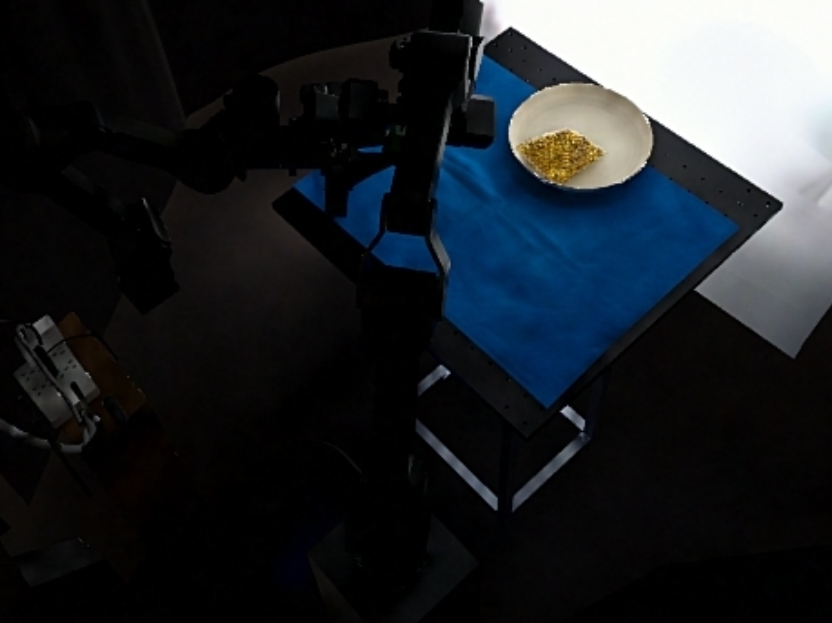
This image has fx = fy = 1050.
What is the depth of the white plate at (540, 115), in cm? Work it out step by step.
Physical span ≈ 19.8 cm
Edges: (509, 138), (651, 138)
Span in the image = 651 − 509 = 142 px
Depth = focal length × physical span ÷ span in the image = 1050 × 19.8 ÷ 142 = 146.4 cm
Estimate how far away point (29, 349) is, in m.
1.615
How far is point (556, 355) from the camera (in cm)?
131.9
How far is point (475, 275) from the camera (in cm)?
141.0
